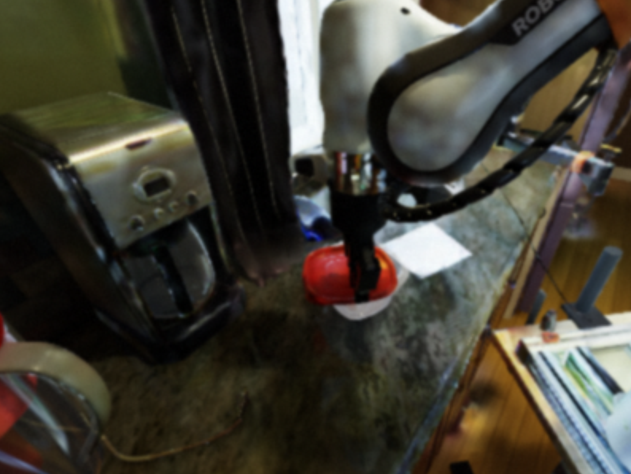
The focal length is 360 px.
From this vantage point, how far off is the clear container at pixel 8,425? Answer in cm. Roughly is fine. Write numbers in words. -> thirty-three centimetres
The white paper sheet at pixel 434,253 or the power cord at pixel 104,439: which one is farther away from the camera? -> the white paper sheet
Straight-line distance, the clear container at pixel 8,425 to the power cord at pixel 104,439? Answer in cm. Roughly is fine. Write numbers in words. -> nineteen centimetres
What's the length of the vector from the point at 27,75 to the white paper sheet at pixel 434,253? Answer in cm. Roughly is fine. Write numbers in words. -> seventy-six centimetres
Calculate the distance from the point at 139,325 to the point at 161,155. Answer in cm. Roughly is fine. Write numbers in words. -> twenty-seven centimetres
Depth to the point at 27,75, please. Answer in cm. Roughly is fine. Write numbers in words. -> sixty centimetres
From the point at 493,419, how far is the point at 577,309? Answer in cm. Roughly is fine. Write numbers in words. -> eighty-four centimetres
If I'm looking through this camera, how far away is the point at 577,309? Answer in cm. Roughly is fine. Write numbers in words. -> seventy-three centimetres
